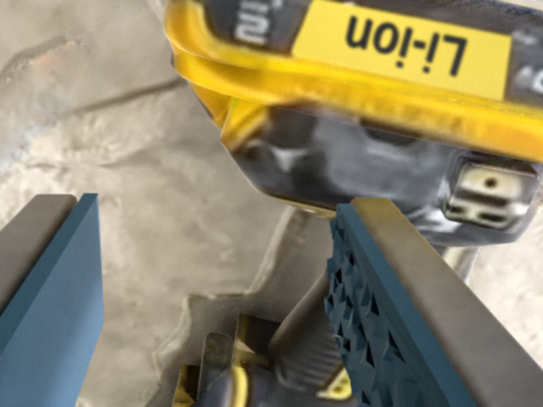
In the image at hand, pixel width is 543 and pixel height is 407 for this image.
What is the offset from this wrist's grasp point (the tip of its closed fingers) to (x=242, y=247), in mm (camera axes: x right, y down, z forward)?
(-2, 7, 128)

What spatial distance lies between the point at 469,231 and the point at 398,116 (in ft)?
0.132

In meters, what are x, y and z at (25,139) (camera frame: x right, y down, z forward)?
(-0.078, -0.020, 0.205)

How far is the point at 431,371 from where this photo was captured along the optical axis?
0.052 metres

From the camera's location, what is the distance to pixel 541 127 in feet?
0.465

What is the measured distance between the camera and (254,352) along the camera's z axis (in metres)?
0.214

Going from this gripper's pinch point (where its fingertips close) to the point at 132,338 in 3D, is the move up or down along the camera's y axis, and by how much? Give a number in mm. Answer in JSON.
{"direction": "down", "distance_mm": 41}

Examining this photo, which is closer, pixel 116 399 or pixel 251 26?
pixel 251 26

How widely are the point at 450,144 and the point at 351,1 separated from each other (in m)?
0.039

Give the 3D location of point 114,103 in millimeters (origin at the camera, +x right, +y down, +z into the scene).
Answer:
(-50, -32, 205)

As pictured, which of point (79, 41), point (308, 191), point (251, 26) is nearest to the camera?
point (251, 26)

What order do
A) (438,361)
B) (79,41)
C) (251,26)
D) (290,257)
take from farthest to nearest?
(290,257) → (79,41) → (251,26) → (438,361)

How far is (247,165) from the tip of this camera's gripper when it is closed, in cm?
6.7

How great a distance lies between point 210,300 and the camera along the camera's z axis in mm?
230

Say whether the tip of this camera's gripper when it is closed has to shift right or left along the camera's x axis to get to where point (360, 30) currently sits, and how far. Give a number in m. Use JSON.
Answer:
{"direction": "right", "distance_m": 0.027}

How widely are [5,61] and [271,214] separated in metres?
0.099

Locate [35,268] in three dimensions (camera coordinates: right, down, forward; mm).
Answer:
(-24, 7, 65)

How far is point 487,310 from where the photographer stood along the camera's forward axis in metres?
0.061

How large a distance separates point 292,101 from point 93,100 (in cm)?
8.6

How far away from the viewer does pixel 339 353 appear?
0.085 meters

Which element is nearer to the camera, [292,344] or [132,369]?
[292,344]

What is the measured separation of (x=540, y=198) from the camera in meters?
0.157

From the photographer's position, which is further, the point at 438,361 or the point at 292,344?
the point at 292,344

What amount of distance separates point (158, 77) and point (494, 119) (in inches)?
4.22

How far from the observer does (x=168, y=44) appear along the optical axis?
0.206 m

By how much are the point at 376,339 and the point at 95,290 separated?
4.1 cm

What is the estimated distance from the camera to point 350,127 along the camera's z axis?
0.486ft
